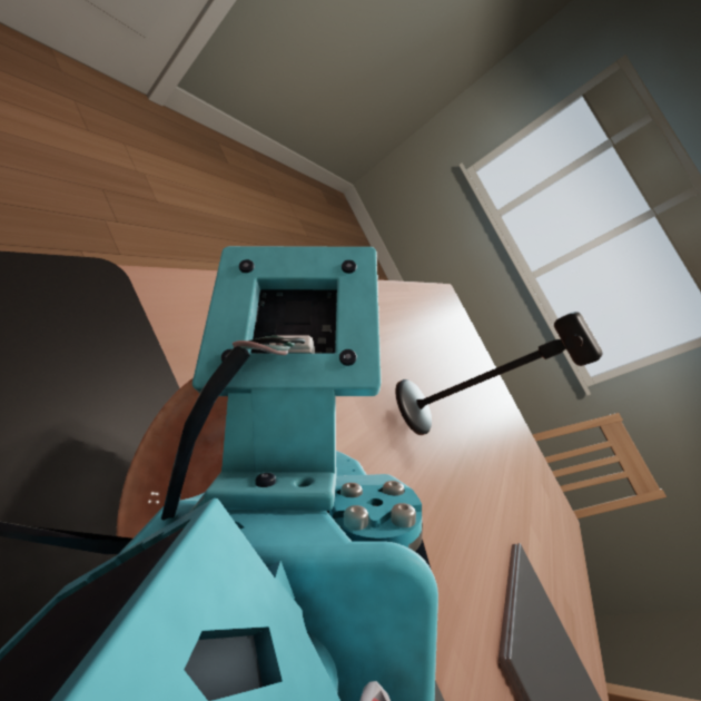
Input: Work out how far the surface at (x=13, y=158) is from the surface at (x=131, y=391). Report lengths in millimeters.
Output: 1251 mm.
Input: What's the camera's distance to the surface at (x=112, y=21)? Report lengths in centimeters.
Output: 128.5 cm.
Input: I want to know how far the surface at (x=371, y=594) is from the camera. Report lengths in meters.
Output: 0.062 m.
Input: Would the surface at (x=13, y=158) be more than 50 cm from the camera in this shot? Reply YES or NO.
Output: YES.
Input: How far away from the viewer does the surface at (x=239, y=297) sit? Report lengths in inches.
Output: 3.6 in.
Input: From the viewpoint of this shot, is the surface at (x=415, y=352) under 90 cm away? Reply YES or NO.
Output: YES.
